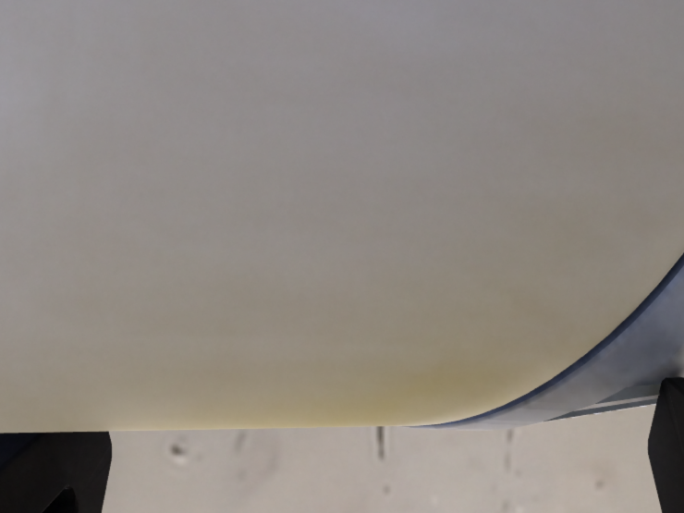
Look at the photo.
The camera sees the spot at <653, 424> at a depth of 5 inches.
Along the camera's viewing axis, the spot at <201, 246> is 2 inches out.
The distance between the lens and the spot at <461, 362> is 3 inches.
